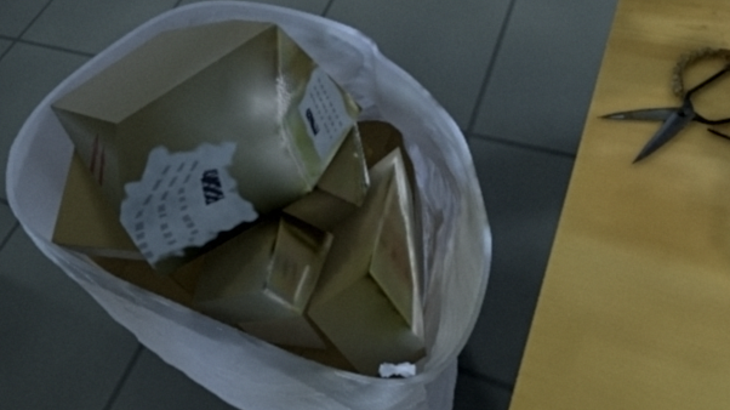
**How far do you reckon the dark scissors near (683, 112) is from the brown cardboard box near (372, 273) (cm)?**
42.4 cm

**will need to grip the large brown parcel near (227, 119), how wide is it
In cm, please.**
28.7 cm

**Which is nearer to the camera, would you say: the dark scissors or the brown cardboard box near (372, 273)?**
the brown cardboard box

